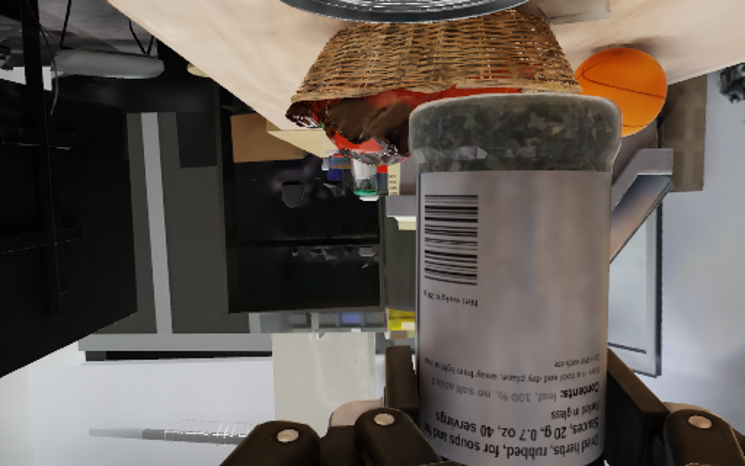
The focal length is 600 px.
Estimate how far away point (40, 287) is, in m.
1.765
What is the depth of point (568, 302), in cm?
12.5
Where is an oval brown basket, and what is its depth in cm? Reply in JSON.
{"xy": [361, 40], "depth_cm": 43.4}
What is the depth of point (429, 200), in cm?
13.4
